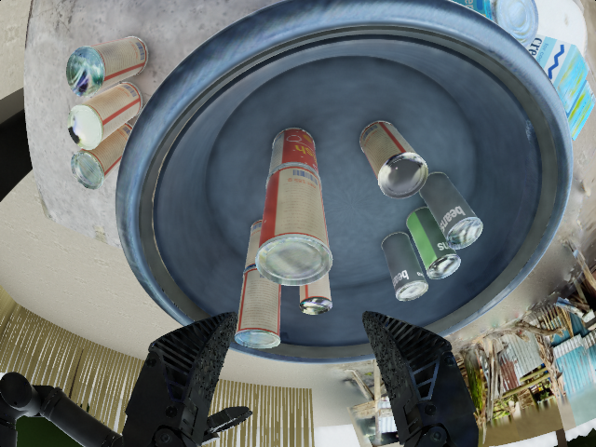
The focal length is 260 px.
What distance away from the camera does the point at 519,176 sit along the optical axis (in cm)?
22.2

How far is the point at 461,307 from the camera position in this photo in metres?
0.35

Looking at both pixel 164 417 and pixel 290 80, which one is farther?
pixel 290 80

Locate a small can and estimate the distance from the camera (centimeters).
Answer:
(291,188), 18.9 centimeters

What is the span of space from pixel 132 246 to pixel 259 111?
194 millimetres

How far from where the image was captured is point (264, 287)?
0.29 m

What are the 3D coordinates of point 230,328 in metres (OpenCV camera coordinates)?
(-0.036, 0.056, 0.125)

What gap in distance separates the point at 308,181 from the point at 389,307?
350 millimetres

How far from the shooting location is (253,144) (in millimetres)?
294

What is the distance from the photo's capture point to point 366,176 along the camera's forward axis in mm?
326

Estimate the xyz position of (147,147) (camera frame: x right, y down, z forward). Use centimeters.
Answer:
(-9.6, -4.8, 13.9)

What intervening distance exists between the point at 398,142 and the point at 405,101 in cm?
7.4

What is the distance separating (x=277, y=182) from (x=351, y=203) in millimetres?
180

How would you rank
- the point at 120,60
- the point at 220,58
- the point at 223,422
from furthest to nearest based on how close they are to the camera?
the point at 223,422 → the point at 120,60 → the point at 220,58

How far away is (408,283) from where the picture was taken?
324 millimetres

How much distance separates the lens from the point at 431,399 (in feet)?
0.23

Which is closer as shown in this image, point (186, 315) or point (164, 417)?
point (164, 417)

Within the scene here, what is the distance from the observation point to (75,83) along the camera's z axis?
0.499 ft
